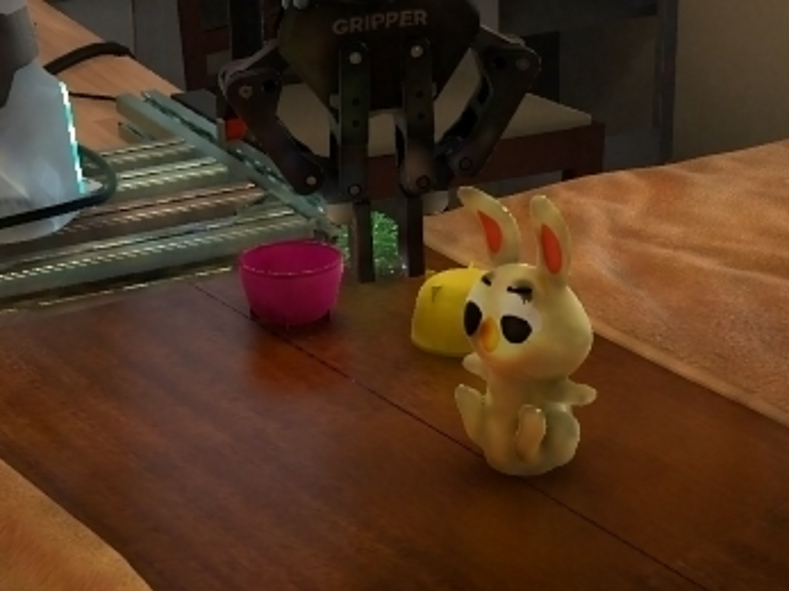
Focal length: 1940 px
| estimated width of the pink cup at [280, 298] | 5.3 cm |
| real distance the cream rabbit toy at [542, 348] to the pink cup at [280, 298] | 24.6 cm |
| farther of the pink cup at [280, 298] and the cream rabbit toy at [542, 348] | the pink cup |
